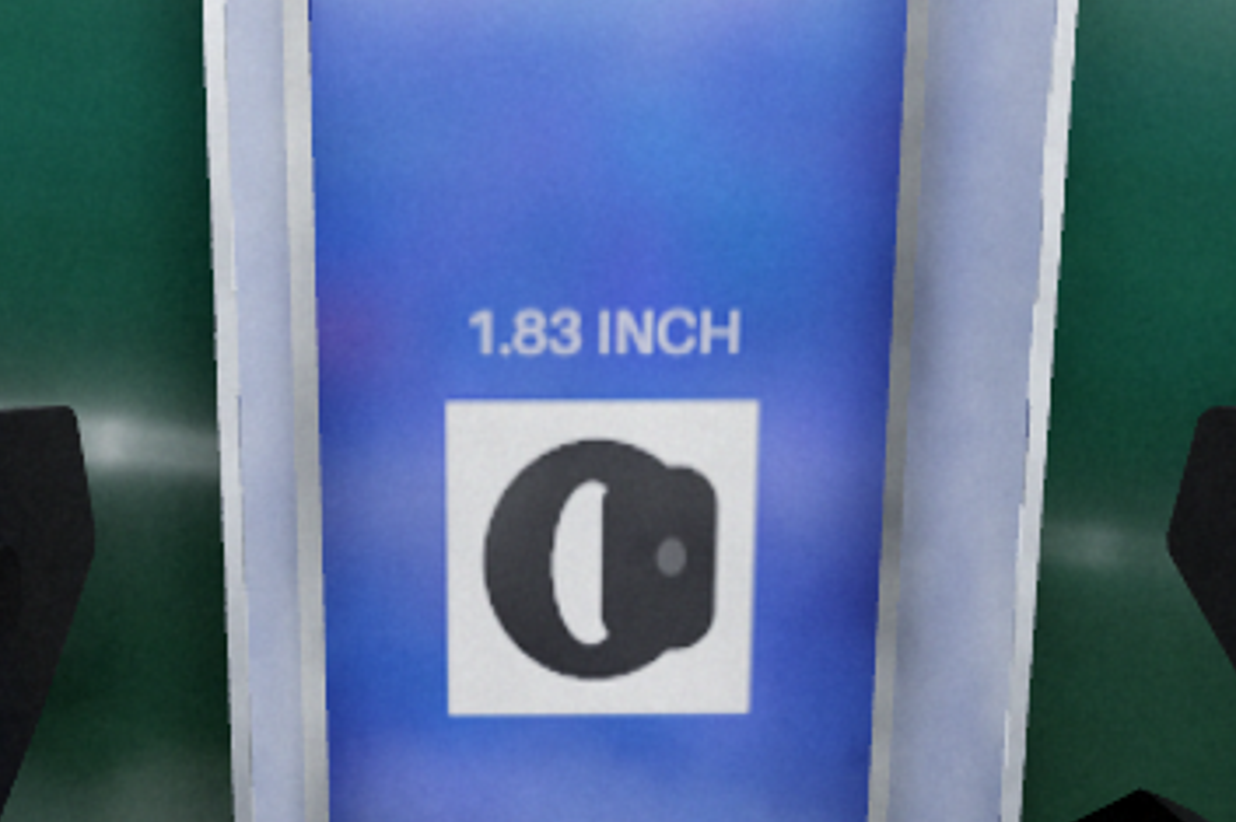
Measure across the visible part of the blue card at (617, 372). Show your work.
Physical size ≈ 5.9 cm
Opposite edges: (319, 372), (888, 372)
Size in pixels = 888 - 319 = 569 px
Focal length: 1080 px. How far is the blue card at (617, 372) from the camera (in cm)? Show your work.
Depth = focal length * physical size / size in pixels = 1080 * 5.9 / 569 = 11.2 cm
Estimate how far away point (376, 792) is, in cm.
11.9
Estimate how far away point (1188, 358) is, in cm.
11.7
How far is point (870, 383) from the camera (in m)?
0.113
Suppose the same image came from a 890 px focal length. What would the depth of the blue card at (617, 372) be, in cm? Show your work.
Depth = focal length * physical size / size in pixels = 890 * 5.9 / 569 = 9.2 cm
